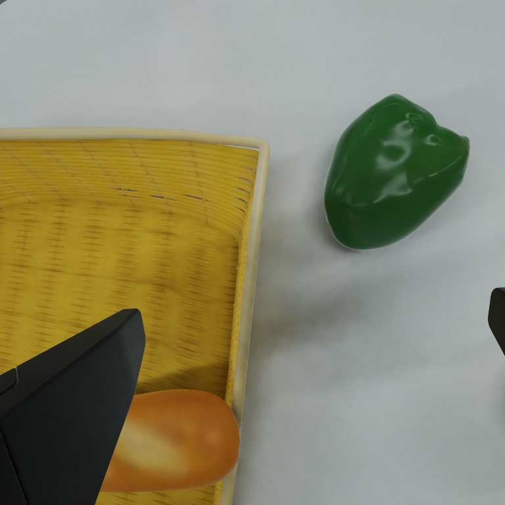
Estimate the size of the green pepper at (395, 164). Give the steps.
Real span ~ 8.6 cm
Opposite edges: (331, 229), (437, 123)
Span in the image = sqrt((437 - 331)**2 + (229 - 123)**2) = 150 px
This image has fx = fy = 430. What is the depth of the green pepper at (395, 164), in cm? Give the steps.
Depth = focal length * real span / span in the image = 430 * 8.6 / 150 = 24.7 cm
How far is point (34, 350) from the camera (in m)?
0.381
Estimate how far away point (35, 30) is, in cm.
42.8
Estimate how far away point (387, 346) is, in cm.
30.6
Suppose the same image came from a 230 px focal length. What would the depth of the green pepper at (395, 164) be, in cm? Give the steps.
Depth = focal length * real span / span in the image = 230 * 8.6 / 150 = 13.2 cm
